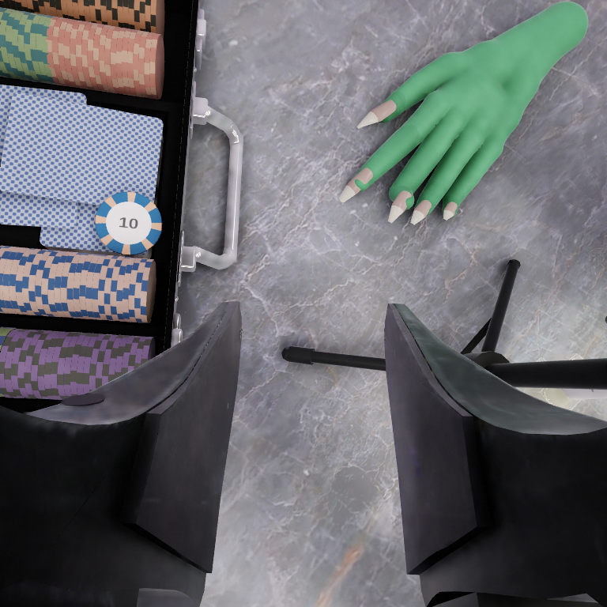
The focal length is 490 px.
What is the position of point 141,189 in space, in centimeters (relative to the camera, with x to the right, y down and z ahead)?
(-10.1, -7.2, 31.0)

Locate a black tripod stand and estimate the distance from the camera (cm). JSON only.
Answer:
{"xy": [542, 375], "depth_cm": 23.2}

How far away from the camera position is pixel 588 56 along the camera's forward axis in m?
0.418

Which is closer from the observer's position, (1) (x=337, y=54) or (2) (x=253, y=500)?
(2) (x=253, y=500)

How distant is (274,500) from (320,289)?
0.144m

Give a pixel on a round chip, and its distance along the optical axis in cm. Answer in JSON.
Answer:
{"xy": [125, 232], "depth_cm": 30.2}

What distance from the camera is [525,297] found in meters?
0.376

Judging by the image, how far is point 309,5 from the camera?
14.89 inches

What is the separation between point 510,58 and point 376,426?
0.938ft

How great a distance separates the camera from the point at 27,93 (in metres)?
0.305

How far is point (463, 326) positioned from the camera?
0.363 m

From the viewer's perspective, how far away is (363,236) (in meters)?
0.359

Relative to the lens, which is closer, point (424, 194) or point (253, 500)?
point (253, 500)

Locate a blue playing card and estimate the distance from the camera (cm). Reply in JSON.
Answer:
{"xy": [107, 140], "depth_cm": 30.9}

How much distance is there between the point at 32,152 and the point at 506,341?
1.125ft

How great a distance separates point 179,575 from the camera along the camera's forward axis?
0.314ft

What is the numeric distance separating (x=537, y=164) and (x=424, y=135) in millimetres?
106

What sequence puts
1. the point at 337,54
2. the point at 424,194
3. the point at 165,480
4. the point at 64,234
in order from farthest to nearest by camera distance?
the point at 337,54 > the point at 424,194 > the point at 64,234 > the point at 165,480

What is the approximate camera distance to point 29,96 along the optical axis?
0.986ft

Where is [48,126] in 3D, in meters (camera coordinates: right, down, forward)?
(-0.155, -0.108, 0.301)
